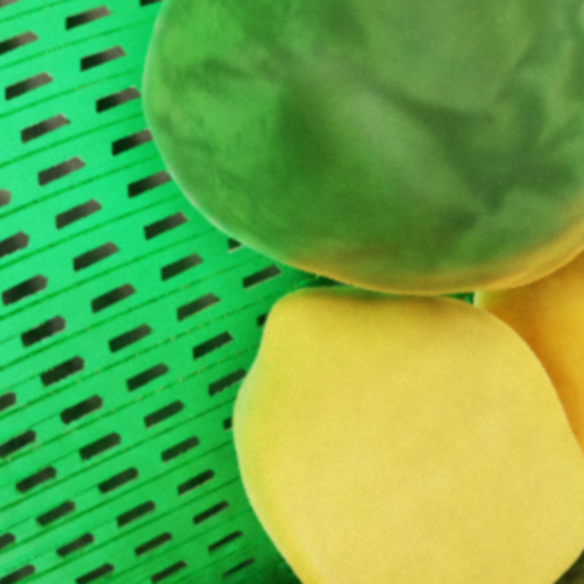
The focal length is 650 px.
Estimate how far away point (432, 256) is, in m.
0.067
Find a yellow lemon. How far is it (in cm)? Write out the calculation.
Position in the image: (448, 546)
Edge pixels: (278, 551), (536, 357)
Size in pixels = sqrt((536 - 278)^2 + (551 - 357)^2) = 323 px
Real size ≈ 4.2 cm
Depth = focal length * real size / size in pixels = 650 * 4.2 / 323 = 8.5 cm
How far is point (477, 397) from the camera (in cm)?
8.0
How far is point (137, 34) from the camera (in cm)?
8.4
